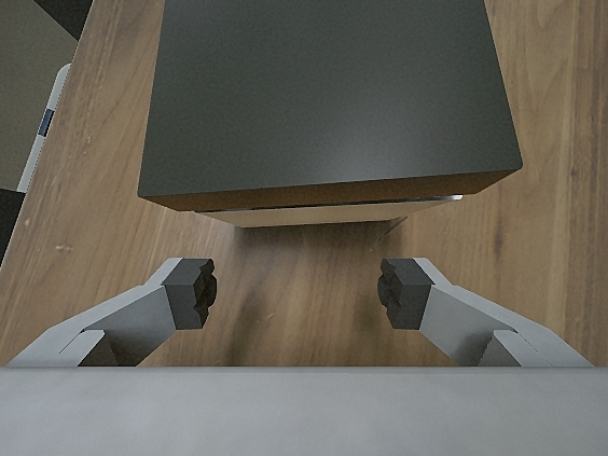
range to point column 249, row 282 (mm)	171
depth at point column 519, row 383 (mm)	37
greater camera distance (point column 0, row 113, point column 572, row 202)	point column 0, row 113
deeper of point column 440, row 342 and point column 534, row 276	point column 534, row 276
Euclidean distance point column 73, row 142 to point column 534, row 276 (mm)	356
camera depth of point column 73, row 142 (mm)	175
